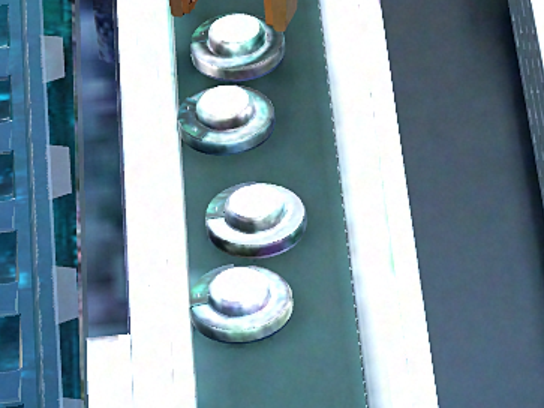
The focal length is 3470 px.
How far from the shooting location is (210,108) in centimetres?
117.7

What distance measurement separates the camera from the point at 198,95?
119.3 cm

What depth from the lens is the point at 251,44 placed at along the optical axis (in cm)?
120.7

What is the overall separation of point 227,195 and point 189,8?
91mm

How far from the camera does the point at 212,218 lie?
1139 millimetres

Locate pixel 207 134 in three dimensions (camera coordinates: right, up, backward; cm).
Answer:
(-2.2, 2.4, -117.5)

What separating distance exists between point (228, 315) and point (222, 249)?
3.9 centimetres

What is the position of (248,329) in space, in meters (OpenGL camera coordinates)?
(-0.008, -0.040, -1.095)

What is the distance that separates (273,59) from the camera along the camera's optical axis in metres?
1.207

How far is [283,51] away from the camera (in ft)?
3.984

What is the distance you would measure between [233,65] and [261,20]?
27 mm

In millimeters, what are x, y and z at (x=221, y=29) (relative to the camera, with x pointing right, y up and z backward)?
(-18, 61, -1212)

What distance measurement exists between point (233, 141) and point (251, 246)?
0.056 metres

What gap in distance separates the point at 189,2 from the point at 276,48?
3.4cm

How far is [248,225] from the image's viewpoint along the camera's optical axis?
1131 mm

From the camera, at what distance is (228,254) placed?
3.718ft

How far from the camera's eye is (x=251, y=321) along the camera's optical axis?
1.098 metres

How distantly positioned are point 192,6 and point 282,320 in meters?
0.155
